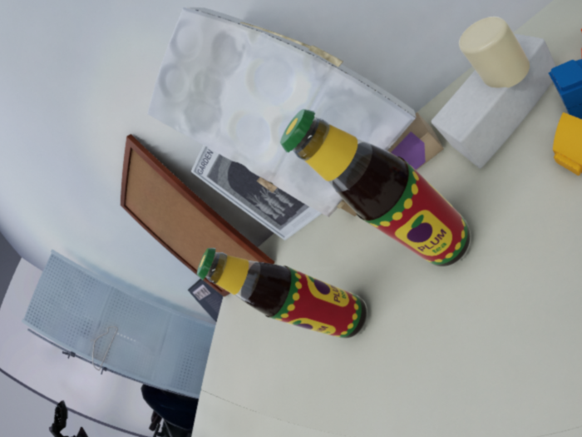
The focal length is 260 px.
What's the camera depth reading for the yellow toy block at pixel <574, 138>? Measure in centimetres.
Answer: 10.5 centimetres.
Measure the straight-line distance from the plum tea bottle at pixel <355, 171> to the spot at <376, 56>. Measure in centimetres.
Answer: 27.1 centimetres.
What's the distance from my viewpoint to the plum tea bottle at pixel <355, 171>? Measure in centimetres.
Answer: 15.0 centimetres.
